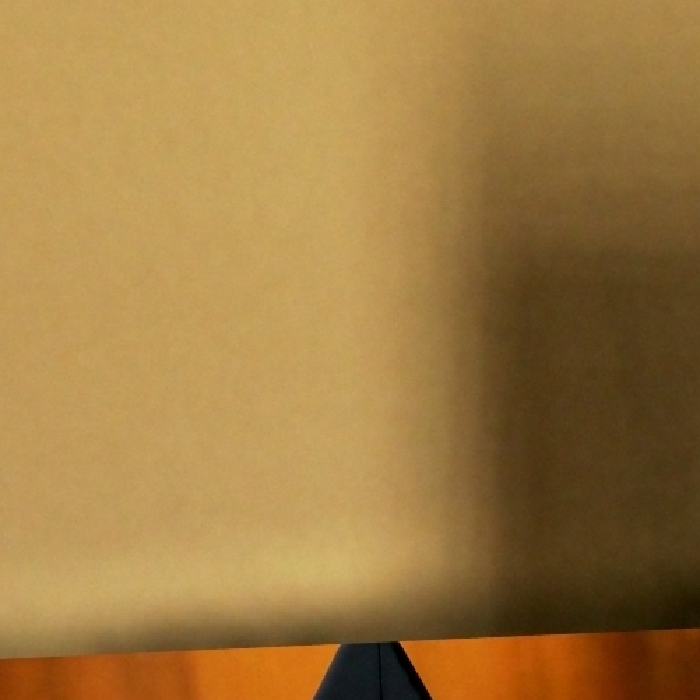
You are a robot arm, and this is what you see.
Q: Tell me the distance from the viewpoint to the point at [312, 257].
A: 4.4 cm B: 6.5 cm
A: B
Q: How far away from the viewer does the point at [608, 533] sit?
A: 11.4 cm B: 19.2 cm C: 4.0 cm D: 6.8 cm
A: D
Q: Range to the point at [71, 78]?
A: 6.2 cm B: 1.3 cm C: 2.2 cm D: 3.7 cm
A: A
